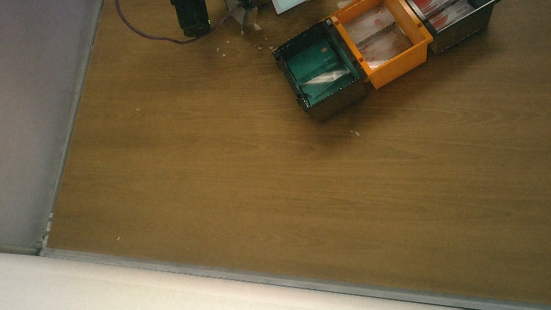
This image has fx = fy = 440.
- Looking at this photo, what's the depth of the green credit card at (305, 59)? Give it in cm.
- Its depth is about 85.8 centimetres.
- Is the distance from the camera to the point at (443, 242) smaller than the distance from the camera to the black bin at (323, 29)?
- yes
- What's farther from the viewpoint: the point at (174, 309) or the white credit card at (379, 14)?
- The white credit card at (379, 14) is the more distant one.
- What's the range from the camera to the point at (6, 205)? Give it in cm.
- Its depth is about 92.0 centimetres.
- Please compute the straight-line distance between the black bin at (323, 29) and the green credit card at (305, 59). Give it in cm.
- About 6.6 centimetres.
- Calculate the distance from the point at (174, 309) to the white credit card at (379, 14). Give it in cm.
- roughly 75.9 centimetres
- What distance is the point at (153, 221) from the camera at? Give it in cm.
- 87.9 centimetres, roughly.
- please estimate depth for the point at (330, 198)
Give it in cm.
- It's about 78.3 centimetres away.
